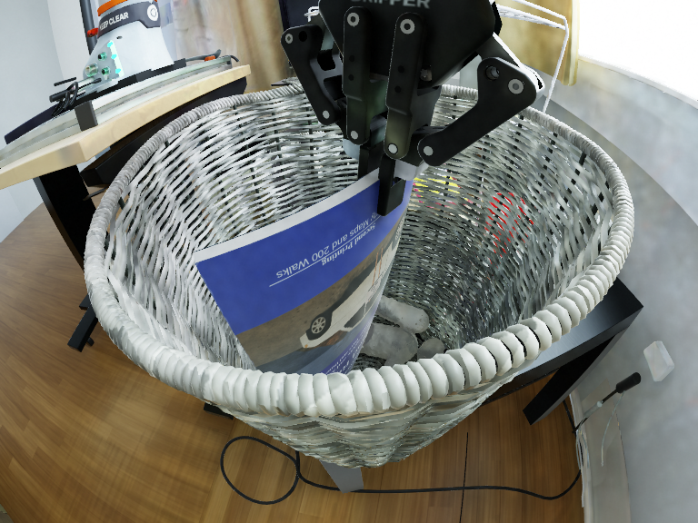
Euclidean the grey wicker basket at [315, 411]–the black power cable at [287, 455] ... 30 in
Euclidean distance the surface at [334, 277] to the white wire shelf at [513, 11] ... 17 in
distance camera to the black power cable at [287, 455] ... 26 in
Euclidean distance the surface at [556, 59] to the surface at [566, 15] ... 5 in
